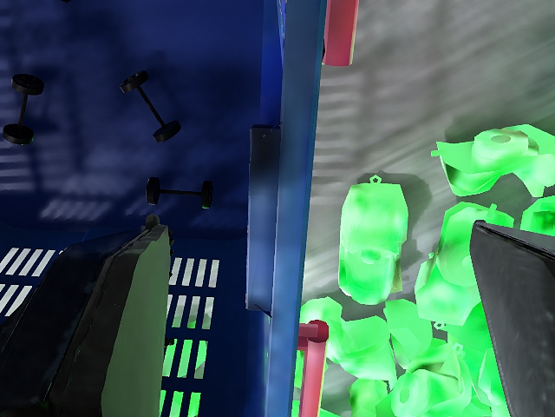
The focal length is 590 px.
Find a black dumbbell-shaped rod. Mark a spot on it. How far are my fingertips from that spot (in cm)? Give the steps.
Where the fingertips would meet: at (315, 233), depth ~ 10.6 cm
Black dumbbell-shaped rod: at (170, 127), depth ~ 24.8 cm
Ahead = object depth - fingertip depth = 24.8 - 10.6 = 14.2 cm
Right of the fingertips ~ -5.1 cm
Down from the fingertips ~ -3.8 cm
Distance = sqrt(ahead**2 + right**2 + down**2) = sqrt(14.2**2 + (-5.1)**2 + (-3.8)**2) = 15.6 cm
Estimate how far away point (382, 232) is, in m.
0.258
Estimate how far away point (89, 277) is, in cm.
7.0
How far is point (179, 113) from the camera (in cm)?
25.5
